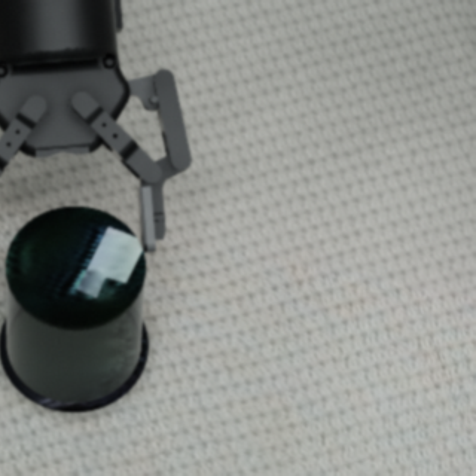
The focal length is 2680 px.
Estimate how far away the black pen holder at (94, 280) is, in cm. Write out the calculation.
Real size ≈ 12.8 cm
Edge pixels: (73, 207), (73, 412)
Size in the image = 412 − 207 = 205 px
Distance from the camera = focal length × real size / size in the image = 2680 × 12.8 / 205 = 167.3 cm
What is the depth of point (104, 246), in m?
1.55
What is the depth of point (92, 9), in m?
1.53
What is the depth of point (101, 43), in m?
1.54
